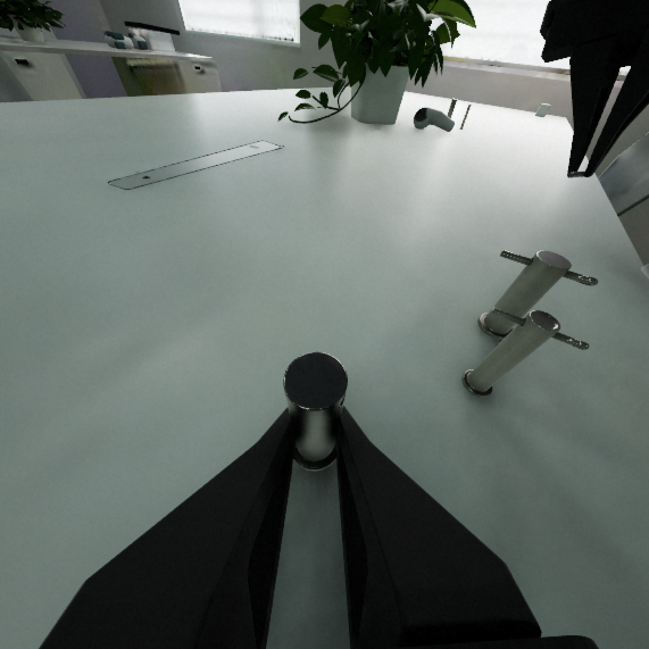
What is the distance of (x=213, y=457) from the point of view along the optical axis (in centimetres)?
12.3

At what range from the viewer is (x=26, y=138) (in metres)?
0.407

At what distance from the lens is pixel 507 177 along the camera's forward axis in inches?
16.70

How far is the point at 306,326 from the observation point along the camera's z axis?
176mm

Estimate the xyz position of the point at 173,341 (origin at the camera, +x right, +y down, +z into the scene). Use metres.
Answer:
(-0.097, 0.010, 0.165)

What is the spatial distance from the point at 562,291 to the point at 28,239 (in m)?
0.493

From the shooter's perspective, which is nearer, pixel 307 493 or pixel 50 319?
pixel 307 493

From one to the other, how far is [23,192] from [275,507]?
0.433 metres

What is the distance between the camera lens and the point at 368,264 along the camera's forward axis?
22.8 centimetres

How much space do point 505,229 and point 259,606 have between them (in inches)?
15.32

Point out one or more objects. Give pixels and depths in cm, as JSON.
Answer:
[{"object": "thick silver metal pin", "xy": [551, 271], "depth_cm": 12.8}, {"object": "table cable cover lid", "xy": [191, 166], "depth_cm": 36.3}, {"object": "tall silver metal pin", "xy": [317, 430], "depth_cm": 7.8}, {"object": "green plant", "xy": [387, 43], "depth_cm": 49.8}]

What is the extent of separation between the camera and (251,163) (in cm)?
39.3

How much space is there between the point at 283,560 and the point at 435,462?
3.12 inches

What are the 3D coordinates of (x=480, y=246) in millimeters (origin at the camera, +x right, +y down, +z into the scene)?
(180, -91, 259)

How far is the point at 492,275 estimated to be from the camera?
0.224 meters

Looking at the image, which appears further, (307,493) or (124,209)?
(124,209)

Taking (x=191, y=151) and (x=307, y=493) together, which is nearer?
(x=307, y=493)

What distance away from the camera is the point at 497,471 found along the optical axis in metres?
0.121
